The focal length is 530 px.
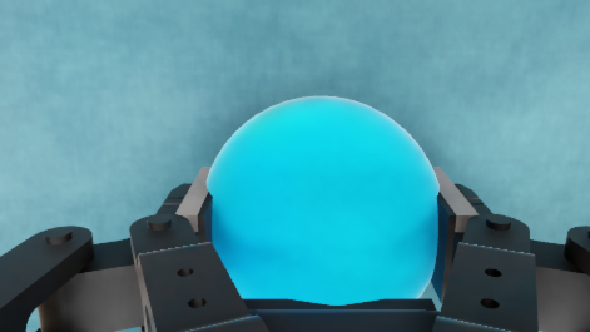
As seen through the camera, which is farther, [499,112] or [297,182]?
[499,112]

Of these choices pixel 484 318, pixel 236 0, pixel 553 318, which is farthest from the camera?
pixel 236 0

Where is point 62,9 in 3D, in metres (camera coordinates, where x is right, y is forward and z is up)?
(-0.067, 0.153, 0.045)

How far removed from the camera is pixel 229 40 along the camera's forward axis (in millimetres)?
155

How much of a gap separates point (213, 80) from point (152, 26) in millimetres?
23

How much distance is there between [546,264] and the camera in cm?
10.3

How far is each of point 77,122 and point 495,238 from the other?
125mm

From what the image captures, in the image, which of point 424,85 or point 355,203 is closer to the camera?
point 355,203

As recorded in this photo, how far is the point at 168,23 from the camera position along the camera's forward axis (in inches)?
6.07

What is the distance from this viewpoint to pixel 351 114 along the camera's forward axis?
12.5cm

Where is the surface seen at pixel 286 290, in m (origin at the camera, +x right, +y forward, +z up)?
(-0.002, 0.115, -0.027)

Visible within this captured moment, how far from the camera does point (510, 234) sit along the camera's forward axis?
10.4 cm

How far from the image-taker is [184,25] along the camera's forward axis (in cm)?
15.4

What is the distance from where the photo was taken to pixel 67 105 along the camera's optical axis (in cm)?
16.2

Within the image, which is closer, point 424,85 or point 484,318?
point 484,318

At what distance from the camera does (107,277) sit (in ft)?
0.337

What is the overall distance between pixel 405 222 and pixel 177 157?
0.081 m

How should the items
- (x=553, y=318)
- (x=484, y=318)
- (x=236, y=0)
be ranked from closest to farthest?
1. (x=484, y=318)
2. (x=553, y=318)
3. (x=236, y=0)

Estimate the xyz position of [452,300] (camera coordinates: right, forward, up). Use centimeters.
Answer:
(2.2, 7.3, -1.8)

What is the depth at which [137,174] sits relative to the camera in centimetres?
16.9

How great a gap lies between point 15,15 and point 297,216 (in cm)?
10.6

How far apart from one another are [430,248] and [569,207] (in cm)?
7.4

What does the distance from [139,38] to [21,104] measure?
43mm
